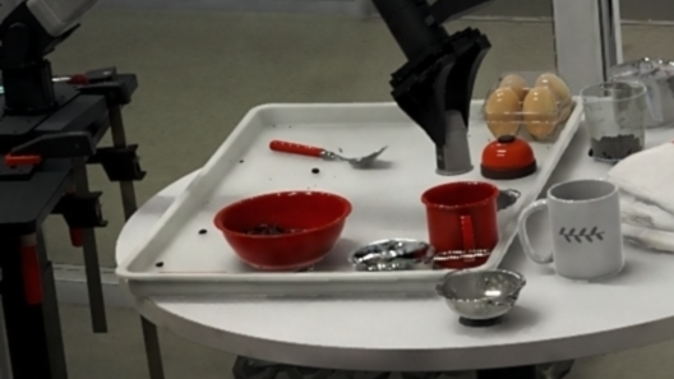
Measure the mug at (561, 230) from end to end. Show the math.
Actual span: about 11.9 cm
Edges: (518, 233), (621, 227)
Span in pixels = sqrt((621 - 518)^2 + (233 - 227)^2) = 103 px
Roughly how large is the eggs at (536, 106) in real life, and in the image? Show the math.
Actual span: about 11.9 cm
Edges: (482, 106), (571, 106)
Span in pixels = 571 - 482 = 89 px
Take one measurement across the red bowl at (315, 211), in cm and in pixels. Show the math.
Actual span: about 14.2 cm
Edges: (221, 230), (343, 230)
Span in pixels = 343 - 221 = 122 px
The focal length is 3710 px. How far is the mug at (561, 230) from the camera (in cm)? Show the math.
Distance from the camera = focal length * actual span / span in pixels = 3710 * 11.9 / 103 = 428.6 cm
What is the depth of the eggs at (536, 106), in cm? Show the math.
Distance from the camera = focal length * actual span / span in pixels = 3710 * 11.9 / 89 = 496.1 cm
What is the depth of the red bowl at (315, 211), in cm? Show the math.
Distance from the camera = focal length * actual span / span in pixels = 3710 * 14.2 / 122 = 431.8 cm
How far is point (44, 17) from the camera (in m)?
4.53
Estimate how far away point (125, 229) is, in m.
4.53
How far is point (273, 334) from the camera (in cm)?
413.8
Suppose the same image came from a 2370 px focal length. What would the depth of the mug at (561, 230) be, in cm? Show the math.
Distance from the camera = focal length * actual span / span in pixels = 2370 * 11.9 / 103 = 273.8 cm
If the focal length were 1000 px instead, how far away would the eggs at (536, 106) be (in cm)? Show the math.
Distance from the camera = focal length * actual span / span in pixels = 1000 * 11.9 / 89 = 133.7 cm
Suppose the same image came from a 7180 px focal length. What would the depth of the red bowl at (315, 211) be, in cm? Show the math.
Distance from the camera = focal length * actual span / span in pixels = 7180 * 14.2 / 122 = 835.7 cm
